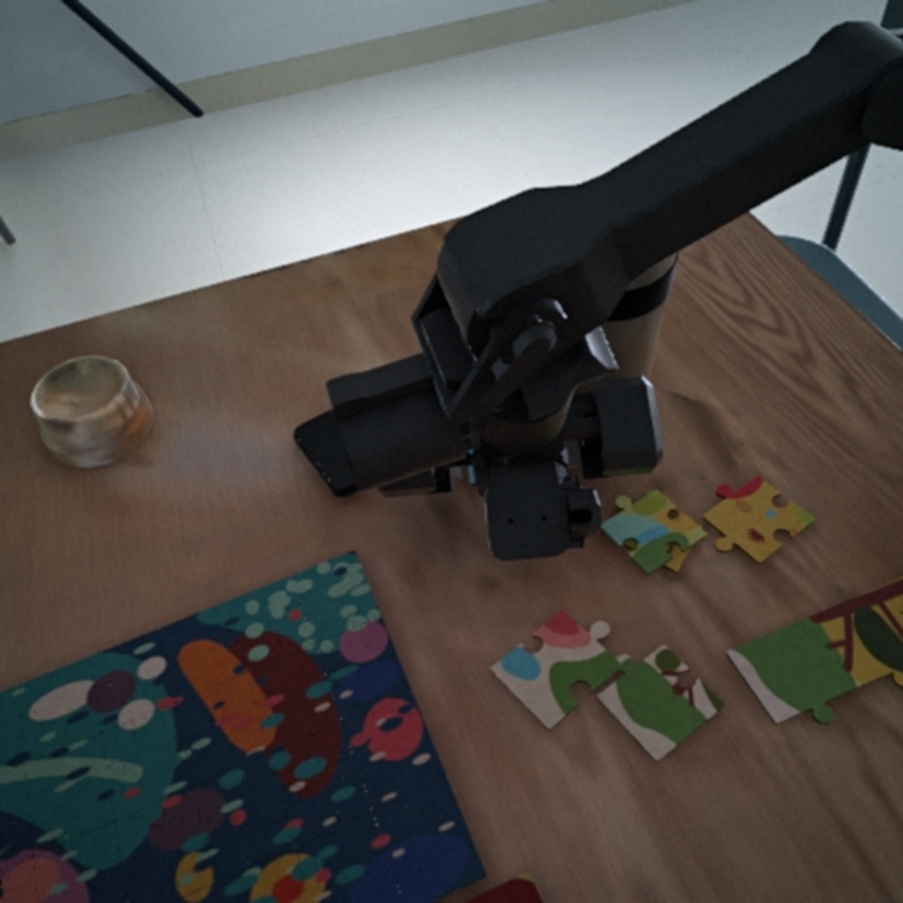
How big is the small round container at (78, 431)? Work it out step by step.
Physical span ≈ 9.1 cm
Opposite edges: (66, 361), (115, 460)
Apparent span = √((115 − 66)² + (460 − 361)²) = 110 px
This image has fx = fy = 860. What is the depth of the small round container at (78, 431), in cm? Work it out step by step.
Depth = focal length × physical span ÷ apparent span = 860 × 9.1 ÷ 110 = 71.1 cm
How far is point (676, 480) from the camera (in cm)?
63.9
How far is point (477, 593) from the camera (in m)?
0.590
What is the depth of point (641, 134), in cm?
228.7
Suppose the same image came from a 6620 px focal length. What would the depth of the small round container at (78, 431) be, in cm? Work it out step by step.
Depth = focal length × physical span ÷ apparent span = 6620 × 9.1 ÷ 110 = 547.7 cm
